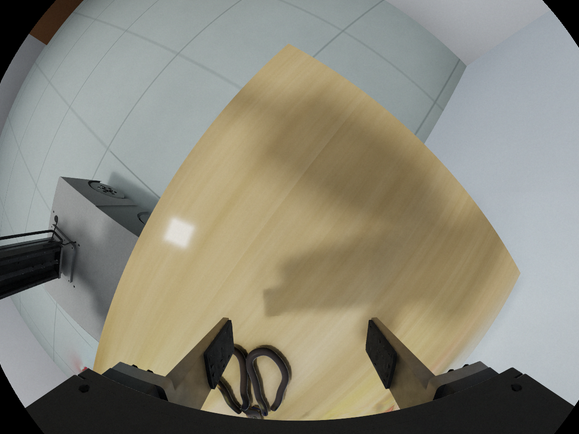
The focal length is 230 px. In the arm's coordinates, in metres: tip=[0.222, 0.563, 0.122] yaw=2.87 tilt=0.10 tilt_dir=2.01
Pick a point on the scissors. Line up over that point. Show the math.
Scissors: at (269, 353)
Spot straight below the gripper: (296, 307)
Gap right in the picture ≈ -0.025 m
Gap up in the picture ≈ -0.041 m
Picture right, in the arm's axes = (cos(yaw), sin(yaw)) = (cos(2.87), sin(2.87)) = (-0.963, 0.268)
Picture up, in the arm's axes = (-sin(yaw), cos(yaw)) = (-0.268, -0.963)
Move = gap right * picture right + gap up * picture up = -0.025 * (-0.963, 0.268) + (-0.041) * (-0.268, -0.963) = (0.035, 0.033) m
Target = tip + move = (0.222, 0.563) + (0.035, 0.033) = (0.257, 0.596) m
Length of the move = sqrt(0.035^2 + 0.033^2) = 0.048 m
Already lined up (within 0.02 m)? 0.048 >= 0.02, so no
